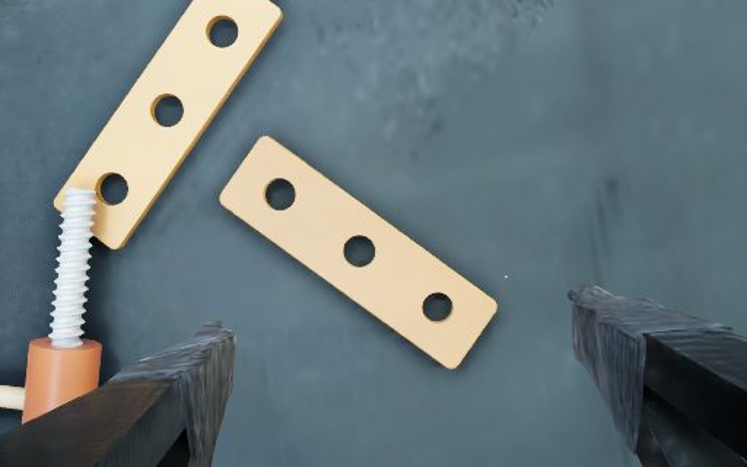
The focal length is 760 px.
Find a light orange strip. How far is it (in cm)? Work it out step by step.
Location: (394, 275)
Opposite edges: (239, 166), (476, 338)
Apparent size = sqrt((476 - 239)^2 + (338 - 166)^2) = 293 px
Physical size: about 10.9 cm
Distance from the camera = focal length * physical size / apparent size = 760 * 10.9 / 293 = 28.3 cm
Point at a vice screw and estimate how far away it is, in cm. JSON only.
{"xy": [75, 361], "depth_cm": 27.0}
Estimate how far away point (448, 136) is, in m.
0.290
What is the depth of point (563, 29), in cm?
28.8
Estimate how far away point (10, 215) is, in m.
0.292
